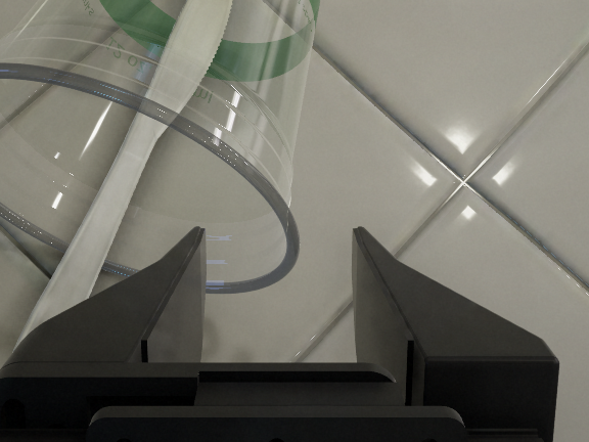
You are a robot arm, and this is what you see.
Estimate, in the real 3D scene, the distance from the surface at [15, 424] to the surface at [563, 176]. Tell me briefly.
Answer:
Estimated: 20.4cm.
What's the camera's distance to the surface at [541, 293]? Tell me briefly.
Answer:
26.9cm, roughly.
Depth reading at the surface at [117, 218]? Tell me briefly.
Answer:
Looks like 24.8cm.
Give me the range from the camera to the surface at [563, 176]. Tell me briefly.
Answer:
28.0cm, roughly.
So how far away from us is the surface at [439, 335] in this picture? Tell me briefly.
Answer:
Somewhere near 14.0cm.
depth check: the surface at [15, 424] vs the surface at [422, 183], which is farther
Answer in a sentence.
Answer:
My answer is the surface at [422, 183].
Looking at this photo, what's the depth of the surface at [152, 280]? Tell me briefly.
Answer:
16.5cm.
